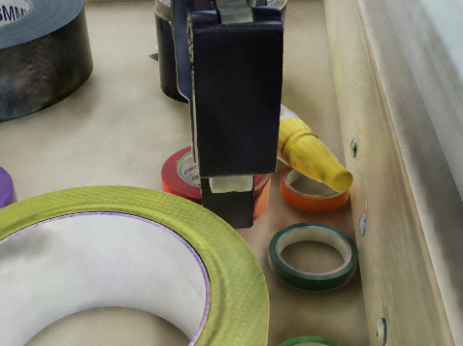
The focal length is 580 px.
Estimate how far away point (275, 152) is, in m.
0.19
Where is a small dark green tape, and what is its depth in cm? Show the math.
Pixel: (323, 283)
Opposite edges: (268, 256), (357, 256)
Size in the image = 357 - 268 = 89 px
Physical size: about 3.6 cm
Distance from the camera = focal length * physical size / size in the image = 580 * 3.6 / 89 = 23.5 cm
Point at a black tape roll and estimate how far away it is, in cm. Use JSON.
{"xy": [1, 31], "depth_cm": 36.8}
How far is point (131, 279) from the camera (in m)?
0.22
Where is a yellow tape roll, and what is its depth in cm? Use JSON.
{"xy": [97, 256], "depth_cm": 21.9}
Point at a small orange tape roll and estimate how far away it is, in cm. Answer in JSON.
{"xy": [285, 177], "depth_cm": 28.4}
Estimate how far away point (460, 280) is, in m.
0.13
